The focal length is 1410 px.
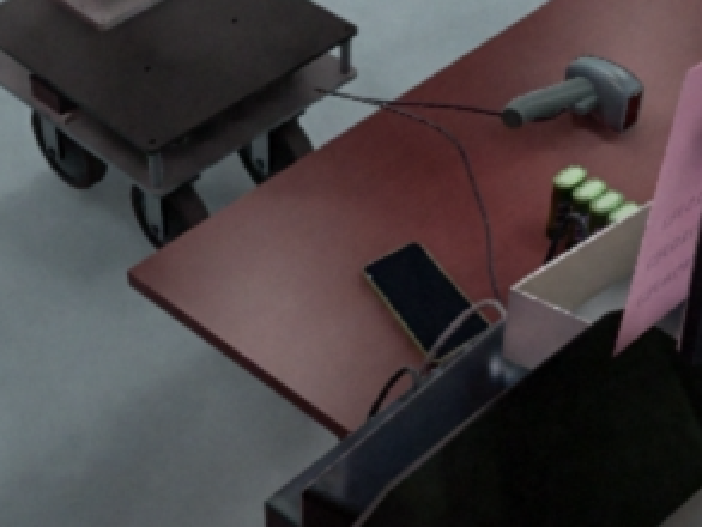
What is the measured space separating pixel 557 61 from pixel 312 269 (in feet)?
1.545

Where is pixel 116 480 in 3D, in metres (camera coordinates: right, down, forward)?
(-0.372, 0.344, 2.211)

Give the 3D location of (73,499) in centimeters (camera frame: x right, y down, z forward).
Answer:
(-43.6, 37.1, 218.2)

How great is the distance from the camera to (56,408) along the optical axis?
231.5 cm

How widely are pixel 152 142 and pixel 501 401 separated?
1.402 meters

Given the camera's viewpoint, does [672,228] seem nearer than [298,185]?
Yes

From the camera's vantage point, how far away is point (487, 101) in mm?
1704

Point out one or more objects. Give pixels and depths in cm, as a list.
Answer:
- grey barcode scanner (621,108): 162.0 cm
- black checkout equipment (542,525): 83.5 cm

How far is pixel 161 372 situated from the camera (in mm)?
2377

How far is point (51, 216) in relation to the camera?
8.718 feet

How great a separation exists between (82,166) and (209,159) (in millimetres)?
402

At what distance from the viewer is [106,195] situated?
2.704m

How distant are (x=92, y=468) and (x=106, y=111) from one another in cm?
57.6

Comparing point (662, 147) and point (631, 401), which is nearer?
point (631, 401)

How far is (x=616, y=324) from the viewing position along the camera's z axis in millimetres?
956

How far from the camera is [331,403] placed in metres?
1.361

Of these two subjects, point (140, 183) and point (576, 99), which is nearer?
point (576, 99)

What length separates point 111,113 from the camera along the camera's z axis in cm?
225.5
